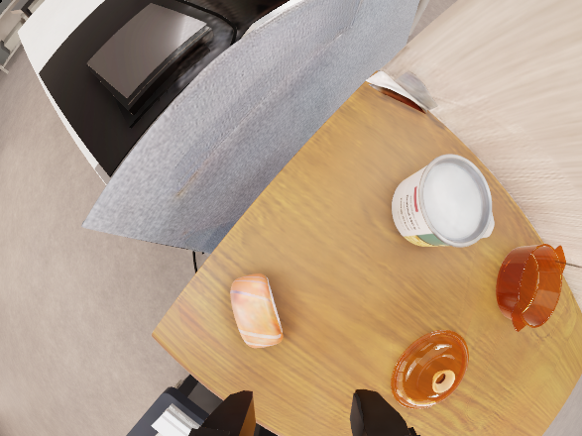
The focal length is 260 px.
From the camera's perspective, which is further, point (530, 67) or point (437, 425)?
point (437, 425)

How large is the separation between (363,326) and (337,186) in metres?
0.121

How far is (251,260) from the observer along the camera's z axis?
0.206 meters

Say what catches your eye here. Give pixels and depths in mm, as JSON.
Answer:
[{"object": "corn can", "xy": [416, 225], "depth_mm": 168}, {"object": "orange transparent lid", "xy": [427, 357], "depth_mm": 178}, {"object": "reddish-brown pot", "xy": [524, 299], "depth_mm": 192}, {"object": "dark grey square box", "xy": [130, 53], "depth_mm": 201}, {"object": "salmon sushi", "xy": [246, 304], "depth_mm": 171}]

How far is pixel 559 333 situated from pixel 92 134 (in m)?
0.630

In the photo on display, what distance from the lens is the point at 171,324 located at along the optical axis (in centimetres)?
20.1

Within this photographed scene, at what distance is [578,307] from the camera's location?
0.188 metres

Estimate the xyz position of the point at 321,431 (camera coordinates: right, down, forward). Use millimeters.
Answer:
(27, 205, 186)

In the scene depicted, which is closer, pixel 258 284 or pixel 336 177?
pixel 258 284

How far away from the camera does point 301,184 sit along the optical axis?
212 millimetres

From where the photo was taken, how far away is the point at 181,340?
0.653 ft

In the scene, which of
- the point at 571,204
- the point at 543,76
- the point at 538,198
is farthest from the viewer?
the point at 538,198

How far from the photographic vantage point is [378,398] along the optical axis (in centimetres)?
9.7

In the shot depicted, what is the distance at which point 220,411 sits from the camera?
9.1cm

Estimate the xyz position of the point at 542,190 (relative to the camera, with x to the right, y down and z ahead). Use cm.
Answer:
(24.2, -2.8, 16.2)

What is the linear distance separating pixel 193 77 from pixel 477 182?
0.867ft

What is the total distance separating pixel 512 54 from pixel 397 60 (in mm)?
111

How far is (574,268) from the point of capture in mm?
170
